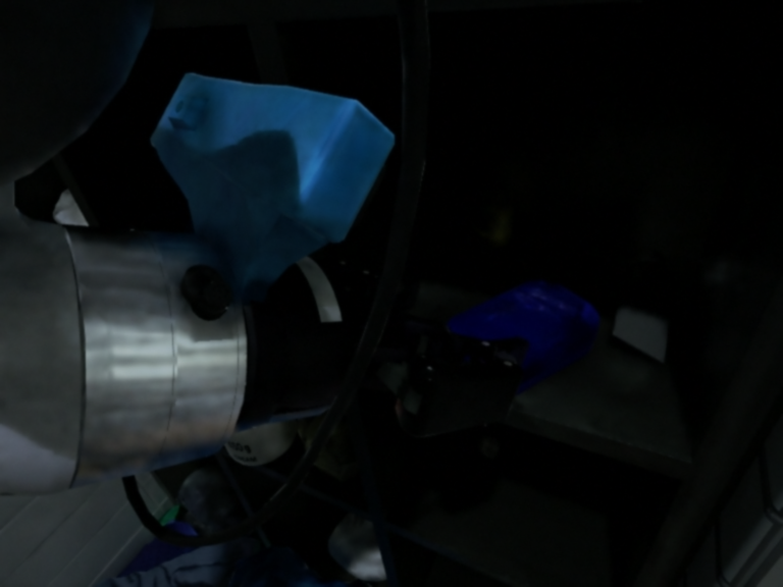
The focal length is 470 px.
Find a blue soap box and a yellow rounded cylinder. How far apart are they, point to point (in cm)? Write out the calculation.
Blue soap box: at (537, 378), depth ≈ 32.5 cm
Yellow rounded cylinder: at (484, 210), depth ≈ 41.0 cm
Offset across the image ≈ 13.3 cm
Depth offset = 41.0 - 32.5 = 8.5 cm
Distance = √(offset across the image² + depth offset²) = √(13.3² + 8.5²) = 15.8 cm
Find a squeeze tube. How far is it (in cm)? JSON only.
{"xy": [650, 298], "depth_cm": 35.9}
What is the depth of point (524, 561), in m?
0.473
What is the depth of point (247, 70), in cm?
50.1
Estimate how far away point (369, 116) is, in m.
0.131
